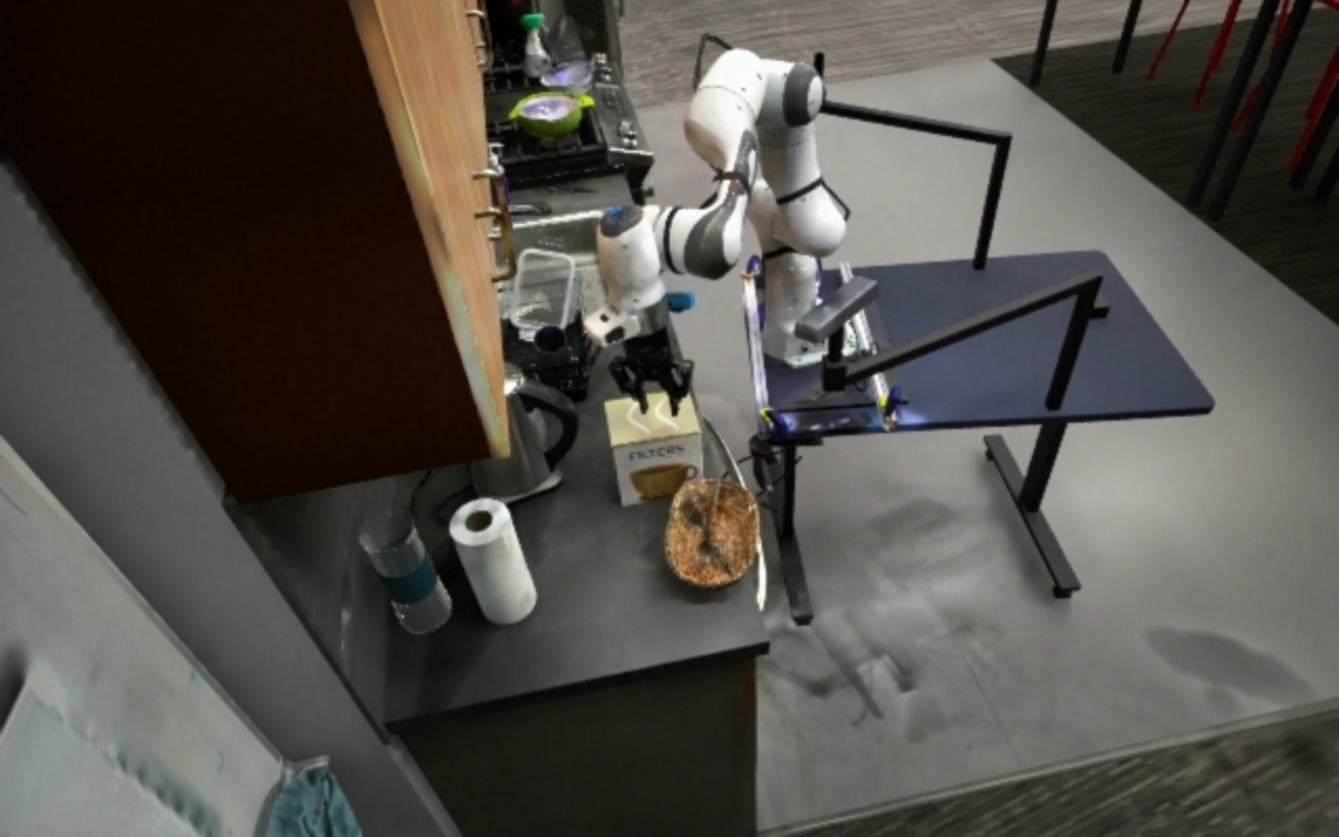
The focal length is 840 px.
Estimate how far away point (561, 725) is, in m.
1.405
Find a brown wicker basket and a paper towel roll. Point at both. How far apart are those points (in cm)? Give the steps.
Brown wicker basket: pixel (745, 499), depth ~ 146.8 cm
Paper towel roll: pixel (513, 599), depth ~ 134.4 cm
Offset across the image ~ 41.2 cm
Depth offset = 146.8 - 134.4 = 12.4 cm
Total distance = sqrt(offset across the image**2 + depth offset**2) = sqrt(41.2**2 + 12.4**2) = 43.0 cm
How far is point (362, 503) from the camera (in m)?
1.375
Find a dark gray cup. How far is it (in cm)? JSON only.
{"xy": [549, 346], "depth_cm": 170.4}
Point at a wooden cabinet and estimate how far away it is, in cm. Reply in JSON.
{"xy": [452, 220], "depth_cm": 82.6}
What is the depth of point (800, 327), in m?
1.251
